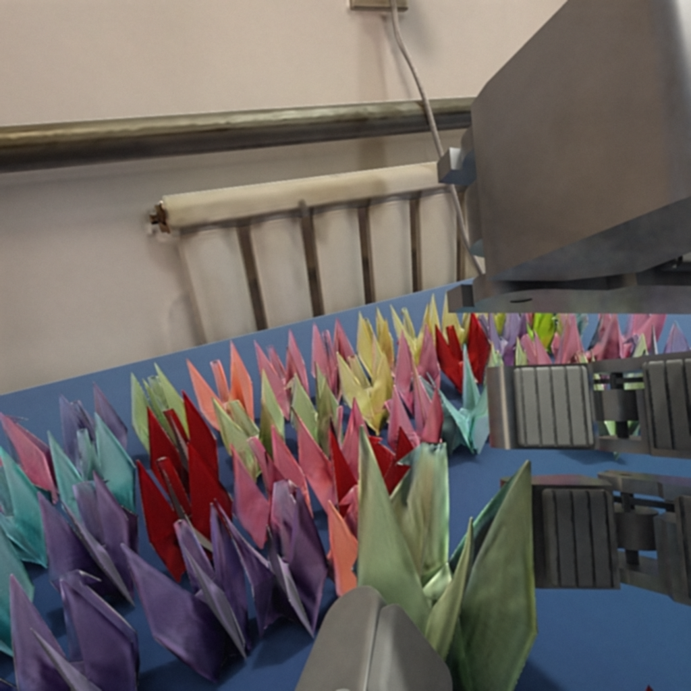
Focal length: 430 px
Operator: Figure out whether pixel <687, 544> or pixel <667, 612> is nearer the camera.
Robot: pixel <687, 544>
Operator: Report the depth difference of pixel <195, 15> with respect to pixel <445, 497>. Give it in inches. Just the number.
Robot: 14.6
Operator: How far into the scene is pixel <547, 374>, counting from the camera (inches)? Just the number.
Robot: 4.5
Operator: Compute the depth of pixel <418, 243> in camera coordinates. Give it in inches. Just the number.
Robot: 25.6
